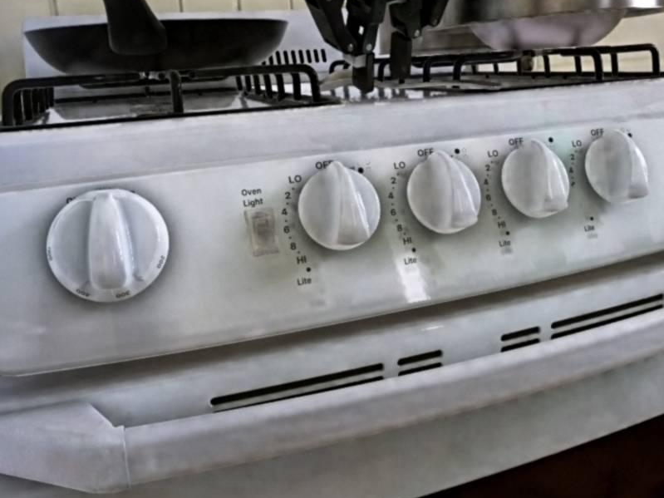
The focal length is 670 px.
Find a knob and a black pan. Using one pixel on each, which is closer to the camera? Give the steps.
Knob: pixel (111, 264), depth ≈ 33.7 cm
Black pan: pixel (63, 46), depth ≈ 60.7 cm
Depths: 33.7 < 60.7
Answer: knob
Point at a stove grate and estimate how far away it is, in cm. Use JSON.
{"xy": [33, 92], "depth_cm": 59.7}
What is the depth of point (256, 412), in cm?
35.9
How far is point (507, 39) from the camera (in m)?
0.57
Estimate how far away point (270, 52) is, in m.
0.71
